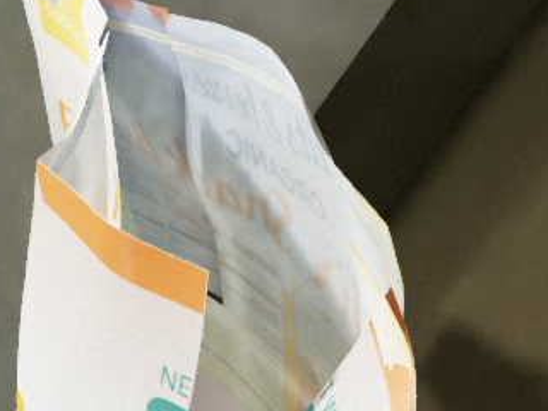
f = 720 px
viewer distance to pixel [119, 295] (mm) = 127
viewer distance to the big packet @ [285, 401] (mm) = 289
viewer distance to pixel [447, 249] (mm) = 561
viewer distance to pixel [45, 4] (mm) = 283
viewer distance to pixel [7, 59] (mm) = 589
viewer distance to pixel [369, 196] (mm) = 665
